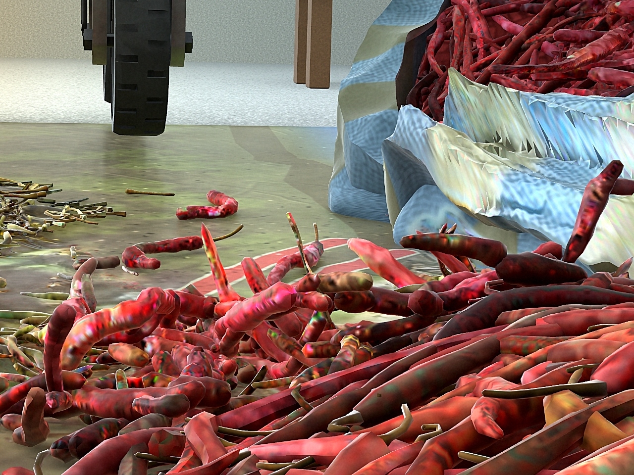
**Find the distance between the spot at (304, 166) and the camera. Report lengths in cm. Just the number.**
109.5

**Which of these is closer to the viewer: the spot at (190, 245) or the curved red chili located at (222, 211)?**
spot at (190, 245)

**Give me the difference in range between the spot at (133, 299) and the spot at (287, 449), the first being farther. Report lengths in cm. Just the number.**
27.2

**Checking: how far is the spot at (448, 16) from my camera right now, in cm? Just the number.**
97.0

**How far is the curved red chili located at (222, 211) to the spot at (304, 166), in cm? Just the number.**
29.7

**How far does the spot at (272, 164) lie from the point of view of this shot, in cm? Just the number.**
109.8

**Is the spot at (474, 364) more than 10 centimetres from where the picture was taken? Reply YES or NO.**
YES

